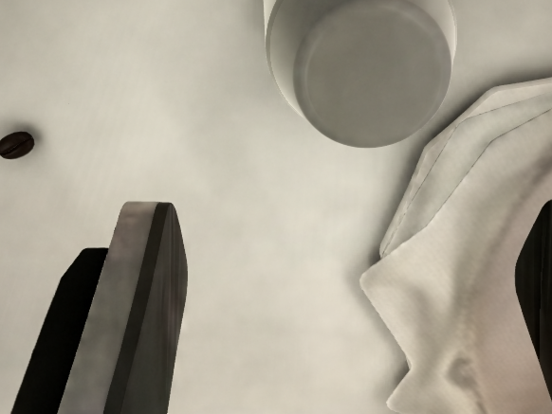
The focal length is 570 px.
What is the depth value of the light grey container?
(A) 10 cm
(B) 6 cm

(A) 10 cm

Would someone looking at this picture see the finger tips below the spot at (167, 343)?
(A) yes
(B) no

(B) no

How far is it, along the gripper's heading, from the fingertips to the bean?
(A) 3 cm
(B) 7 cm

(B) 7 cm

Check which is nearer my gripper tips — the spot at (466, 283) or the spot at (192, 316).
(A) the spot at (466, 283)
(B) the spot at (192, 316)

(A) the spot at (466, 283)

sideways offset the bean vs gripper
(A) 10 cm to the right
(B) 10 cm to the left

(B) 10 cm to the left

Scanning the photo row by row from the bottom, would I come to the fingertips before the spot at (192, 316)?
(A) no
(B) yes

(A) no

